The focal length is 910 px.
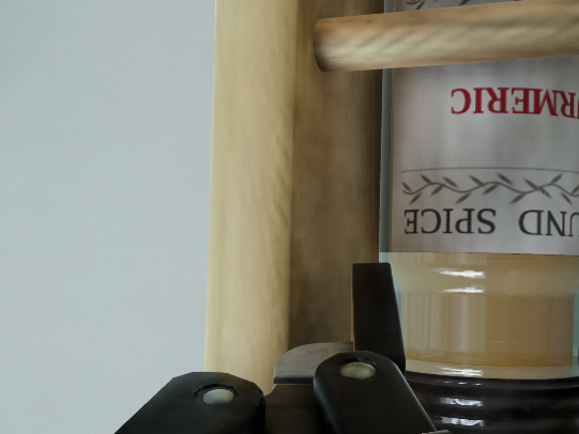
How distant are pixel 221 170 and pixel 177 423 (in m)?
0.06

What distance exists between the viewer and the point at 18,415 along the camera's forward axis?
29.7 centimetres

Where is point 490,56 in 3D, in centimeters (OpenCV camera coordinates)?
(3.4, -2.7, 15.4)

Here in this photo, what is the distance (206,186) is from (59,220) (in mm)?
55

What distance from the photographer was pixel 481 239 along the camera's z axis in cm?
16.9

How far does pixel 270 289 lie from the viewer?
15.4 centimetres

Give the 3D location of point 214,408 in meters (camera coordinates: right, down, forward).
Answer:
(-0.009, 0.024, 0.112)

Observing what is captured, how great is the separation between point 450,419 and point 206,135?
132 millimetres

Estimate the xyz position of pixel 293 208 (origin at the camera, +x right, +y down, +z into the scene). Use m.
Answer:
(0.001, -0.001, 0.157)

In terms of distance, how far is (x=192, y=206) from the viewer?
274 mm

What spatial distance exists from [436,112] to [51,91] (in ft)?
0.54

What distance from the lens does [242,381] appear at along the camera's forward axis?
11.8 cm

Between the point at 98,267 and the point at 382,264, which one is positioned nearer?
the point at 382,264

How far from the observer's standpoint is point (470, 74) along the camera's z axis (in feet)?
0.56

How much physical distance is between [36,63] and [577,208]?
0.639ft

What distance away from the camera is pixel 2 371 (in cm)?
30.0

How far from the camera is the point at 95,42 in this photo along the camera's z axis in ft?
0.96

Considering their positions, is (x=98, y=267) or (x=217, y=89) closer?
(x=217, y=89)

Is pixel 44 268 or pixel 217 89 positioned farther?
pixel 44 268

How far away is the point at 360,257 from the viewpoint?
0.19 m
